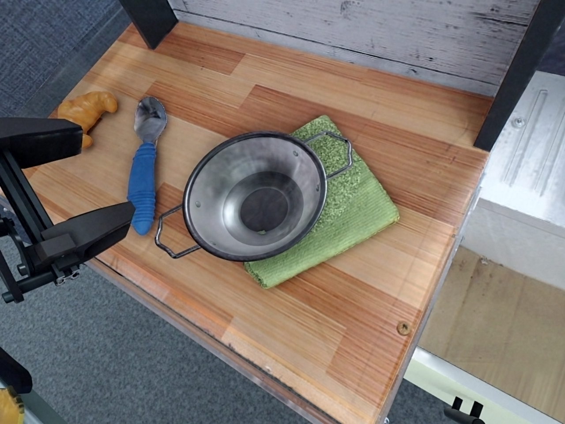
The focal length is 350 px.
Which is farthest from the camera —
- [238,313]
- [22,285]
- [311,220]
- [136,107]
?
[136,107]

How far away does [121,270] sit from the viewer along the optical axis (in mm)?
271

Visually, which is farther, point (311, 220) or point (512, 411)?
point (512, 411)

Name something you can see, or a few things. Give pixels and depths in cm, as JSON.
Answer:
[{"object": "silver metal container", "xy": [258, 163], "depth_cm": 26.4}, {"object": "spoon", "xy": [141, 197], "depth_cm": 27.6}]

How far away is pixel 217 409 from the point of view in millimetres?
772

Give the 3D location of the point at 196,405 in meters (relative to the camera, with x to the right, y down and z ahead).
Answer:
(-0.193, 0.432, 0.784)

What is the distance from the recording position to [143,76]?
0.36 metres

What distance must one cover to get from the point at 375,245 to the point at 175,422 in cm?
76.3

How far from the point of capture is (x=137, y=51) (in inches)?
15.00

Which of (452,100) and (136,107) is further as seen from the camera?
(136,107)

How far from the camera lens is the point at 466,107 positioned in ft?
0.88

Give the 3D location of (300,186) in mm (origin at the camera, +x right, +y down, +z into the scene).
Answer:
(13, -19, 252)

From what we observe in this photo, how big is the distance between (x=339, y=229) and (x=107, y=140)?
241 millimetres

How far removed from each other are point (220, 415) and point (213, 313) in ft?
2.13

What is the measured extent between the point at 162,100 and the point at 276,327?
24.3 cm

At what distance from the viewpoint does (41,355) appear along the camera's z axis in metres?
0.91

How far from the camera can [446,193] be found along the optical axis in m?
0.24

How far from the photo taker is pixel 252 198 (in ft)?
0.86
